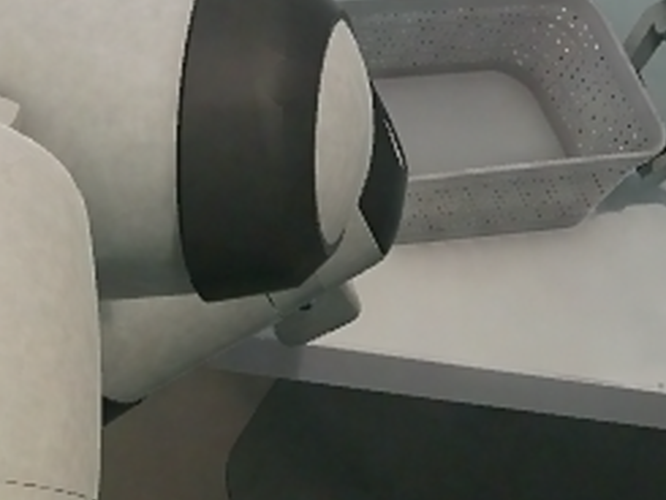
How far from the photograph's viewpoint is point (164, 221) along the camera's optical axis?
1600mm

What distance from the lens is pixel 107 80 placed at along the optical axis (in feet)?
5.224

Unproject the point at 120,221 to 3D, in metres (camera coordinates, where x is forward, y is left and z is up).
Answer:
(1.600, 0.062, 0.008)

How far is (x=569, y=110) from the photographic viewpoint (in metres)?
2.434

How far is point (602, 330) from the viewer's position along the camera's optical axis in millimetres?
2358

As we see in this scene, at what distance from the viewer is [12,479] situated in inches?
59.46

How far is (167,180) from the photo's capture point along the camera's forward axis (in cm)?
159.4

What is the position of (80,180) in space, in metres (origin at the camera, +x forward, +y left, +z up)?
(1.595, 0.073, 0.020)

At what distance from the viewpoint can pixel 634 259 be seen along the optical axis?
7.860 ft

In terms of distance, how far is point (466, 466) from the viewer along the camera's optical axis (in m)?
3.383

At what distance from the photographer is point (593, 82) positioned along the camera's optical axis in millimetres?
2398
